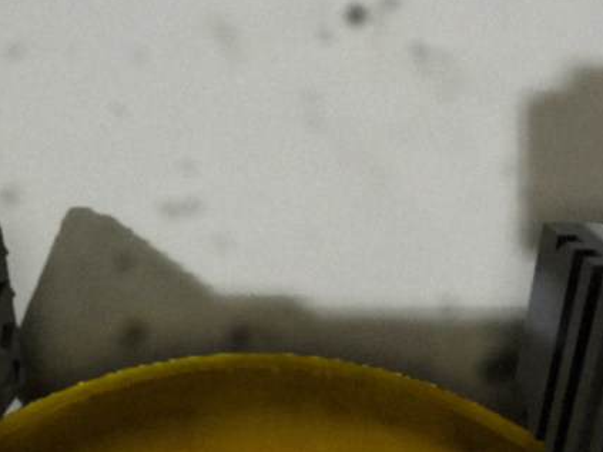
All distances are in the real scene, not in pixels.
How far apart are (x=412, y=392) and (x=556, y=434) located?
0.02m

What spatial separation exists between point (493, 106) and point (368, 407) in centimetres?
4.8

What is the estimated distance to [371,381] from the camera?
2.89 inches

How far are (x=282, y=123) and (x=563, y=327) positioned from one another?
0.05 m

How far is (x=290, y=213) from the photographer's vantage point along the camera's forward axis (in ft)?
0.27

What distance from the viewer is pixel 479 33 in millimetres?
91

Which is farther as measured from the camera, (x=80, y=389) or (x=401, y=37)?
(x=401, y=37)

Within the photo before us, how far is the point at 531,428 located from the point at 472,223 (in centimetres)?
2.8

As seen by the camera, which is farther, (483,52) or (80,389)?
(483,52)

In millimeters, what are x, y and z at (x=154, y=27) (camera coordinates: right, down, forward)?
(-22, -30, 90)

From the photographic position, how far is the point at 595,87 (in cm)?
9.0

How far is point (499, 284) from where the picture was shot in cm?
8.2

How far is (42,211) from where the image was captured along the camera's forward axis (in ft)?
0.27

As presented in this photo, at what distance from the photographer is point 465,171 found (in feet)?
0.28

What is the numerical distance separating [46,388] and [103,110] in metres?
0.04

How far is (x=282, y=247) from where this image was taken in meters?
0.08

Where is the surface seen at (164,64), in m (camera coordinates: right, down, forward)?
(-0.021, -0.024, 0.088)

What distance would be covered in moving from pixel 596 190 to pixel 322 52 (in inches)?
1.77

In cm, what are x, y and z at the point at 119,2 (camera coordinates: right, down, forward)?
(-2.8, -3.5, 9.1)

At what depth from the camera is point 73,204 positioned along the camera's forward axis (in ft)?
0.27
